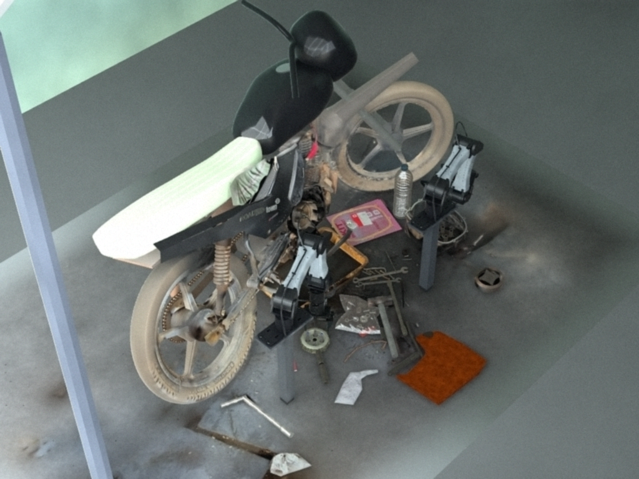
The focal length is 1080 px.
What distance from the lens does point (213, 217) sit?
12.226 ft

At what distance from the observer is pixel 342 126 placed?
4.325 meters

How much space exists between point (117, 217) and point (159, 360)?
53.2cm

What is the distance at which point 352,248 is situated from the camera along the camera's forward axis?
177.59 inches

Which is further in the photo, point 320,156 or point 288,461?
point 320,156

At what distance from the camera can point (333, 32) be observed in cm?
406.0

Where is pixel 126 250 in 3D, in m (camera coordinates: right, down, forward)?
(-0.627, 0.036, 3.504)

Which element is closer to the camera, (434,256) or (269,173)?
(269,173)

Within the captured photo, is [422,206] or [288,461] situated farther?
[422,206]

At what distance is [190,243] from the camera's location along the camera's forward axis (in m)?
3.640

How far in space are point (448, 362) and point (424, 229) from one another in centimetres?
52.3

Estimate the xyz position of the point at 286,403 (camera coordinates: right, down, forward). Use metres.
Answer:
(-0.122, 0.612, 4.019)

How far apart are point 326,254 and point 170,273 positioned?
72.8 cm

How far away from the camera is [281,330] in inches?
146.28

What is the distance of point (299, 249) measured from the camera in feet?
12.431

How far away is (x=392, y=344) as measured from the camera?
420.1 centimetres

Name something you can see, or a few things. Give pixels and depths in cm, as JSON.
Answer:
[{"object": "flat square slab", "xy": [445, 362], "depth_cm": 414.8}, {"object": "clear parts bag", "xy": [356, 310], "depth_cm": 432.4}, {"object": "motorcycle", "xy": [160, 227], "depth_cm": 355.6}, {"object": "clear plastic bottle", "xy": [401, 176], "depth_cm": 457.2}, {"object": "white scrap", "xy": [346, 391], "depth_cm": 404.9}]

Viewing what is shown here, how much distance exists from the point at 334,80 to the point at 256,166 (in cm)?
54.9
